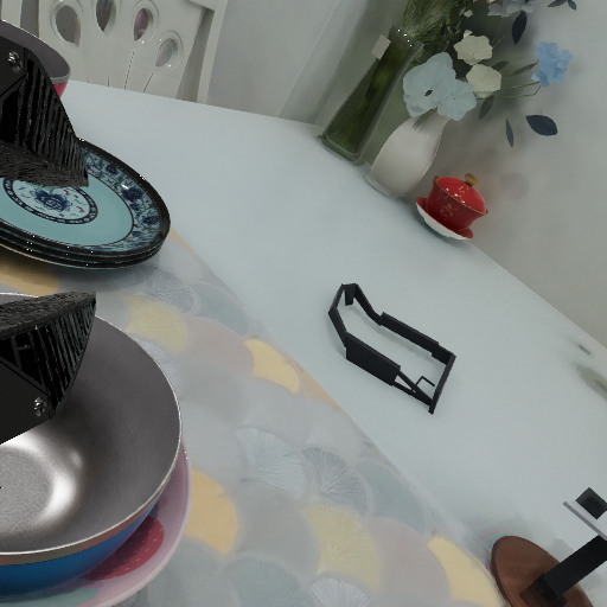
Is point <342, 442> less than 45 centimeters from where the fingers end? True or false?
True

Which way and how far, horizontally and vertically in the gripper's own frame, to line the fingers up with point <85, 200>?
Left by 13.2 centimeters, up by 3.0 centimeters

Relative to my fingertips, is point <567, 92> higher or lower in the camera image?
Higher

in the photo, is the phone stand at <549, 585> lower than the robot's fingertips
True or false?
True

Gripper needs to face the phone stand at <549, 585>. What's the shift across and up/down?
Right by 21.7 centimeters, down by 22.8 centimeters

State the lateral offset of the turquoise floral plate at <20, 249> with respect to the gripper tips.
Left by 12.8 centimeters

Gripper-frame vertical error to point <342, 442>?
Down by 14.8 centimeters

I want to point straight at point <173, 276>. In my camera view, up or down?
Down

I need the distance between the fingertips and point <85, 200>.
~31.0 centimeters

